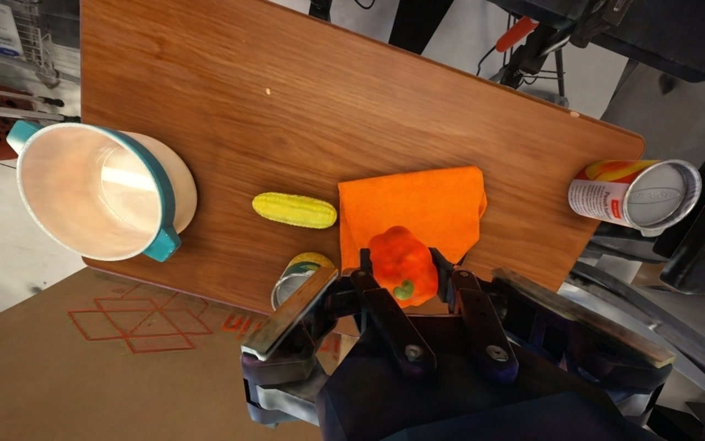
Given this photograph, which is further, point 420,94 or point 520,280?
point 420,94

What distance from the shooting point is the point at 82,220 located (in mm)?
239

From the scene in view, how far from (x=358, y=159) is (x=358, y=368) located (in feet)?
0.699

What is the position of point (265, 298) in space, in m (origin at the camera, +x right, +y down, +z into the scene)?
(-0.114, 0.103, 0.297)

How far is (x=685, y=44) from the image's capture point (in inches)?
8.80

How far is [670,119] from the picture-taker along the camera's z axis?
45.6 centimetres

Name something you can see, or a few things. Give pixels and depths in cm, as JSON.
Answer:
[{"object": "white pot", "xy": [93, 186], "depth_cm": 25.4}, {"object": "peach can", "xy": [587, 198], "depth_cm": 23.7}]

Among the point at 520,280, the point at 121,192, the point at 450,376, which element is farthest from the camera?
the point at 121,192

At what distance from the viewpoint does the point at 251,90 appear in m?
0.234

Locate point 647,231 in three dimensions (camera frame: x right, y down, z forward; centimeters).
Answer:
(27.6, 1.1, 21.1)

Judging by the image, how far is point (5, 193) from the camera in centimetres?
104.1

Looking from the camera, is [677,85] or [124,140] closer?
[124,140]

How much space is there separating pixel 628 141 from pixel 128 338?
59.6 cm

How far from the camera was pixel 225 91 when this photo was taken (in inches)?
9.23

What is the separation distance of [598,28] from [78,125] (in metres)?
0.442

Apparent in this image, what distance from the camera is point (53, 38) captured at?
2.855 ft

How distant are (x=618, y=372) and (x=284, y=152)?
0.269 m

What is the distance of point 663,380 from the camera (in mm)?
70
